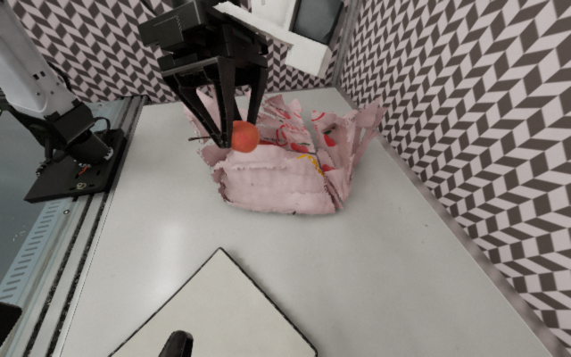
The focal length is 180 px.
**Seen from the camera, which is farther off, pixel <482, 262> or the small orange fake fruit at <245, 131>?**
pixel <482, 262>

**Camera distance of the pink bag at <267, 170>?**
~33.6 cm

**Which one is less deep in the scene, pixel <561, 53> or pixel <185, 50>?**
pixel <185, 50>

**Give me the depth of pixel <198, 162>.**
~46.5 cm

